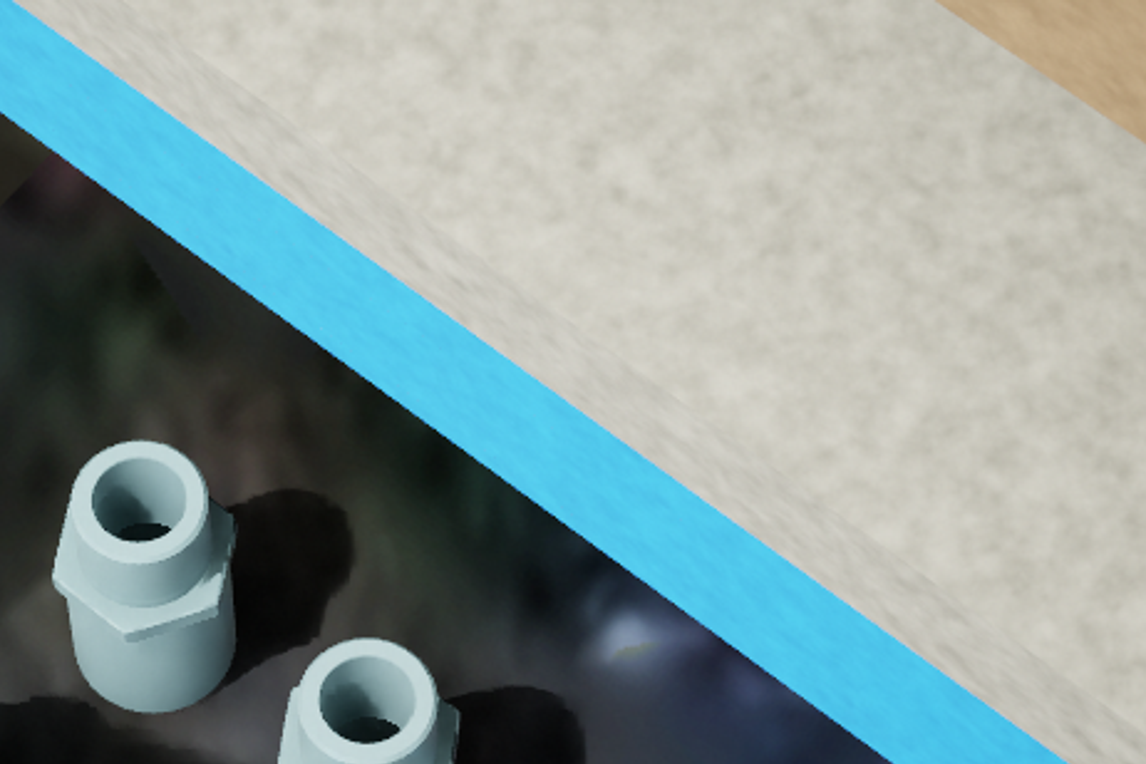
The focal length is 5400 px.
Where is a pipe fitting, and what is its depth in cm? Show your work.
Position in the image: (130, 596)
Edges: (52, 574), (230, 578)
Size in pixels = √((230 - 52)² + (578 - 574)²) = 178 px
Real size ≈ 3.3 cm
Distance = focal length · real size / size in pixels = 5400 · 3.3 / 178 = 100.1 cm
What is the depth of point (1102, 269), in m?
0.476
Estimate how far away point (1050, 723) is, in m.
0.468
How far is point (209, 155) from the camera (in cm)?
50.5
